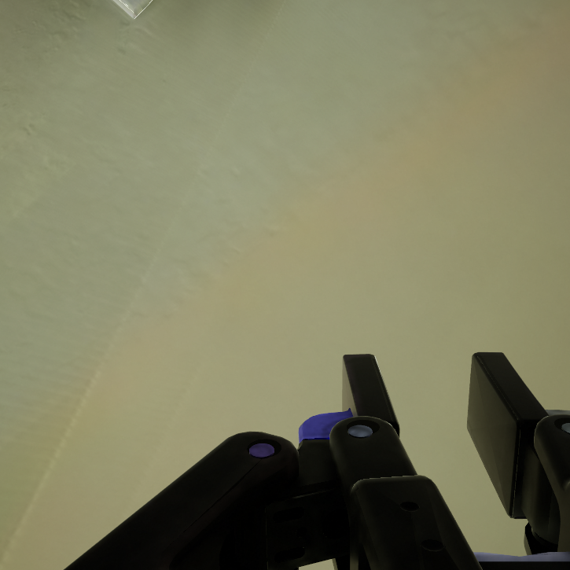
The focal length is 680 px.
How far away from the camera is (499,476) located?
0.142 meters

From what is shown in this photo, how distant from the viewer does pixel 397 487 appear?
0.097 metres

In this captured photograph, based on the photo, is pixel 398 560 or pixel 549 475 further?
pixel 549 475

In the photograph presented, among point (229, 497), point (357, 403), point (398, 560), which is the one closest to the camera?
point (398, 560)

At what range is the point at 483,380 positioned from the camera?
155 mm

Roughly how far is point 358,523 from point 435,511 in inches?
0.44

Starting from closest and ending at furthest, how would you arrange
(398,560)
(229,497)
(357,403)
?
(398,560) → (229,497) → (357,403)

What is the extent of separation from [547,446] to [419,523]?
4.1cm

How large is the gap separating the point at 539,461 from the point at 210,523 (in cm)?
6.2

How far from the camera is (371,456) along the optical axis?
0.114 metres

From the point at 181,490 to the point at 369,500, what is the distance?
30 millimetres

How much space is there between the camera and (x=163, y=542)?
94 millimetres

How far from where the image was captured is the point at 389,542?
0.086 meters

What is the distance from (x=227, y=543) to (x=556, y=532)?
5.9cm

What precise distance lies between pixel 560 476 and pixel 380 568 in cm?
4.2

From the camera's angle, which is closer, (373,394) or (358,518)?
(358,518)

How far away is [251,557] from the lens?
0.117 m

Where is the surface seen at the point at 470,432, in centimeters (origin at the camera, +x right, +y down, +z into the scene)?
(4.6, 3.6, 16.8)

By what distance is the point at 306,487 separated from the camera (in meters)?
0.115

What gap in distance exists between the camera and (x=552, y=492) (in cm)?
12.2

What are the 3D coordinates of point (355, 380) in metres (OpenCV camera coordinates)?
(0.016, 0.021, 0.150)

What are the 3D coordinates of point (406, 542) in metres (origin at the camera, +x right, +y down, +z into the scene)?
(0.015, 0.032, 0.085)

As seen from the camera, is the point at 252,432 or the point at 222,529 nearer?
the point at 222,529
